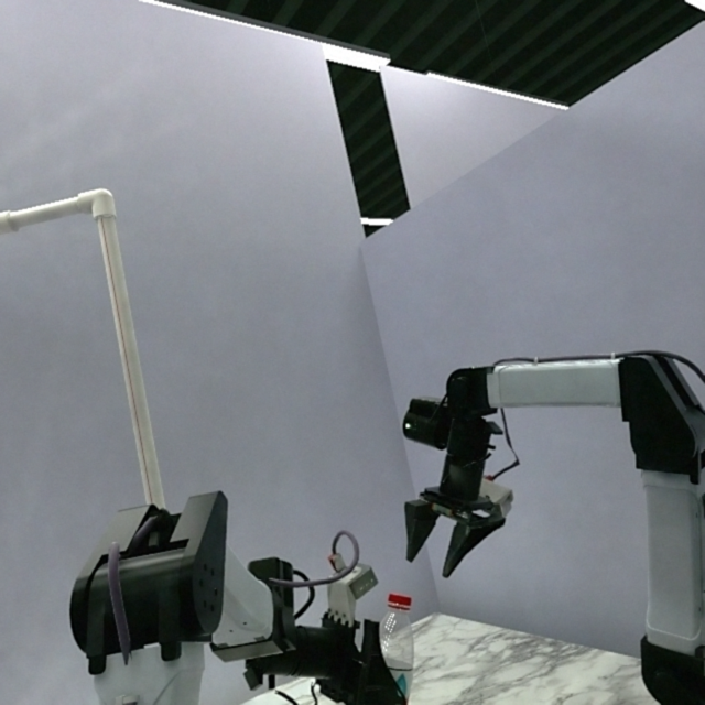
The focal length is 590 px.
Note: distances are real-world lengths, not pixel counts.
Between the point at (563, 669) and the point at (90, 679), what's the distance? Reply in plain English.
Answer:
Looks like 0.804 meters.
Between the point at (683, 67) and the point at (647, 251), what's the distance? Reply in plain English.
Answer:
Looks like 0.277 meters.
Between the point at (401, 457) and the point at (15, 503), what's the distance? Reply in plain English.
Answer:
Looks like 0.847 meters.
How far does the point at (401, 457) lie from the point of view of this shot? Reply in plain English.
Answer:
The point at (401, 457) sits about 1.489 meters away.
delta depth the point at (268, 220) vs the point at (683, 67)? Reply in plain English.
Answer:
Something like 0.527 meters.
